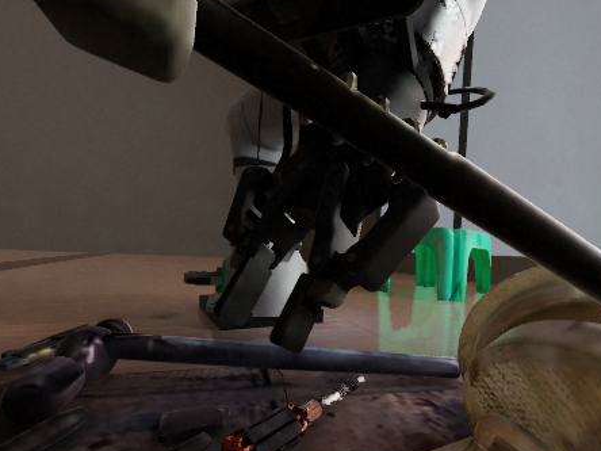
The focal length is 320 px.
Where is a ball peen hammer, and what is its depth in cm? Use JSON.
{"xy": [29, 402], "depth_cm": 18.0}
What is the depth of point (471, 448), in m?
0.11
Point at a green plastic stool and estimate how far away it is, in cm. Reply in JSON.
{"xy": [440, 251], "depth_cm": 92.6}
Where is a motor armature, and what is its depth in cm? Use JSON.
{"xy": [261, 443], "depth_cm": 15.1}
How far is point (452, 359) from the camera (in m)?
0.29
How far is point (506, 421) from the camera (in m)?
0.10
